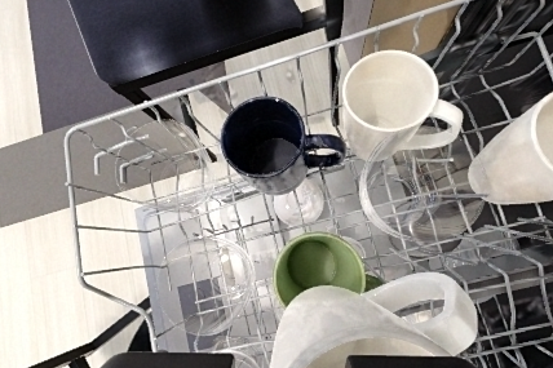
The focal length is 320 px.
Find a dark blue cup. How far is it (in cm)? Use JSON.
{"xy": [266, 149], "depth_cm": 40.6}
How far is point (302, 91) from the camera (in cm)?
33.9
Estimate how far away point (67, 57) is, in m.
1.210
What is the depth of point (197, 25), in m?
0.509
